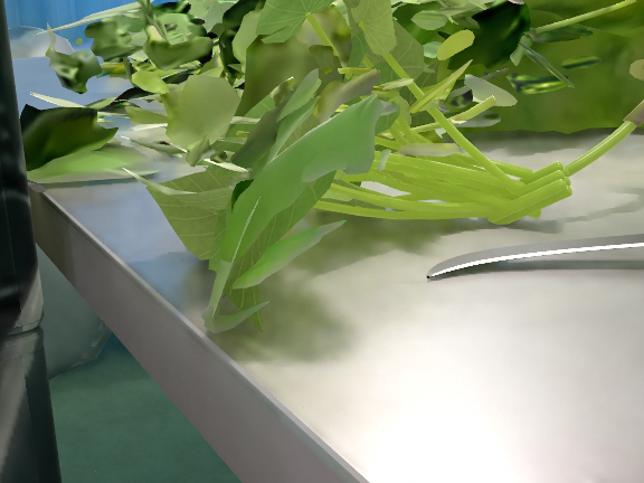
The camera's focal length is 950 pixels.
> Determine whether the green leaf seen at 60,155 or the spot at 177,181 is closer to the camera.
the spot at 177,181
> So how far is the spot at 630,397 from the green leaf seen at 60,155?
approx. 39.3 cm
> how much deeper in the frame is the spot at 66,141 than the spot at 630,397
approx. 30.0 cm
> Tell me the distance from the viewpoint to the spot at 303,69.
approx. 38.9 cm
